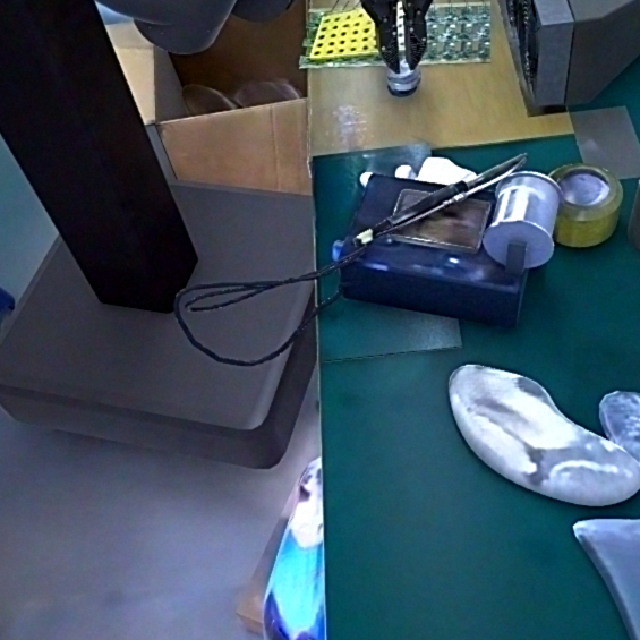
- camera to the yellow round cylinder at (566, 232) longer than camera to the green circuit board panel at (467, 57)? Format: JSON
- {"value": false}
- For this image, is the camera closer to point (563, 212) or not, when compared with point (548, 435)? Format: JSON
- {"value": false}
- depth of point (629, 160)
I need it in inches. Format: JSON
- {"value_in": 40.0}
